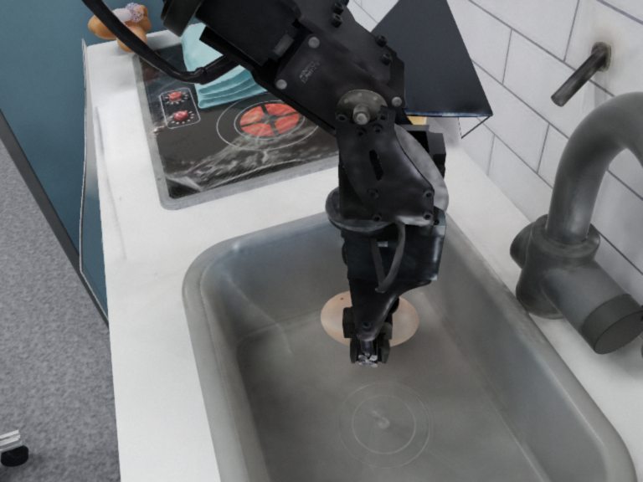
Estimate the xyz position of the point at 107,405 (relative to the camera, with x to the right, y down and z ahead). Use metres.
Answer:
(-0.394, 0.303, 1.028)

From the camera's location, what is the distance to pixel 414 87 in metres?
0.265

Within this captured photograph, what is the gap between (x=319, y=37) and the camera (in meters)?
0.206

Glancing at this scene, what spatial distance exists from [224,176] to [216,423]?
8.09 inches

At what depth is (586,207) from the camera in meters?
0.267

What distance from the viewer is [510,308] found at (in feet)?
1.033

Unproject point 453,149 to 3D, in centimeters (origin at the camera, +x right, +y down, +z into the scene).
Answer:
(10.3, -7.2, 43.6)

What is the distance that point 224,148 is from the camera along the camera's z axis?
1.491 feet

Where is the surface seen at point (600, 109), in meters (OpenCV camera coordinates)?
(0.107, -0.050, 0.213)

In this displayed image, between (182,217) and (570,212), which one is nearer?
(570,212)

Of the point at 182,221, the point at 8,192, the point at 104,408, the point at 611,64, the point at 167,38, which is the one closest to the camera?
the point at 611,64

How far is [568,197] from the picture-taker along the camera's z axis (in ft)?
0.868

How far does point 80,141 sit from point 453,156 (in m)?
0.526

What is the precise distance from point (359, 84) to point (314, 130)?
0.249 metres

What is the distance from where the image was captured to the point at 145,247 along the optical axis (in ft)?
1.258

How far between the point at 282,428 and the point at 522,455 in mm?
143

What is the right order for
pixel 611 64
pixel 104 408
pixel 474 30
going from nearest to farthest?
pixel 611 64, pixel 474 30, pixel 104 408

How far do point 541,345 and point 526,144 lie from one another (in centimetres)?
12.9

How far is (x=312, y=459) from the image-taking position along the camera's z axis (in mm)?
332

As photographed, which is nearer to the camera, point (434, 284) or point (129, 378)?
point (129, 378)

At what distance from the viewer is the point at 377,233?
0.268 metres

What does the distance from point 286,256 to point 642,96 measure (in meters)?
0.241

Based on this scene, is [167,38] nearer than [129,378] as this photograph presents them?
No
